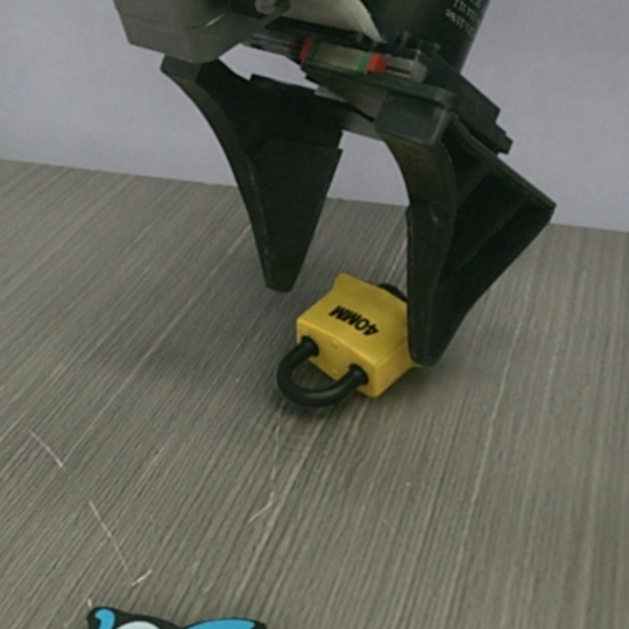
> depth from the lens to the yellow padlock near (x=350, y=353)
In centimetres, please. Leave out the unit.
35.9
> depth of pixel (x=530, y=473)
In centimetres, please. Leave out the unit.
32.9
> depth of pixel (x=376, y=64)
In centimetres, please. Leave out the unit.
27.4
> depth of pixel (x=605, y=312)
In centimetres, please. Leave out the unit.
41.1
